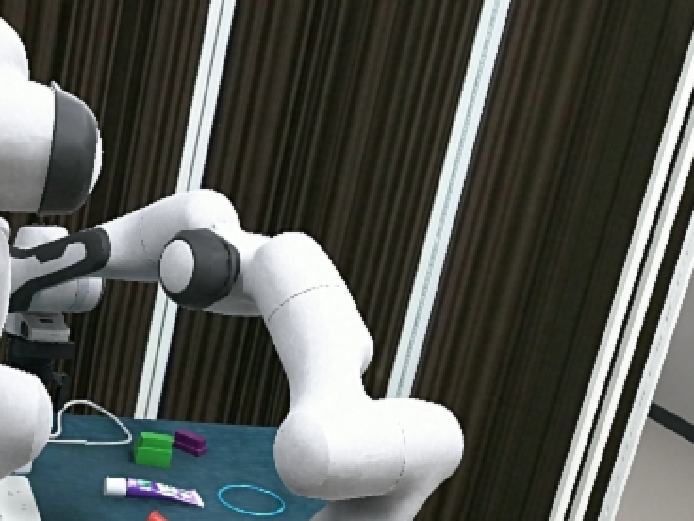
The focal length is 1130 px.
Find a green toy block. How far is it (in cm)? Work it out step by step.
Location: (146, 448)
Edge pixels: (134, 447), (171, 452)
Size in pixels = √((171 - 134)² + (452 - 447)²) = 37 px
Real size ≈ 6.5 cm
Depth = focal length · real size / size in pixels = 1130 · 6.5 / 37 = 198.5 cm
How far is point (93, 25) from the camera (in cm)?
231.2
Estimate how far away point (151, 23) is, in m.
2.335
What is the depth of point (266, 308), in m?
1.368
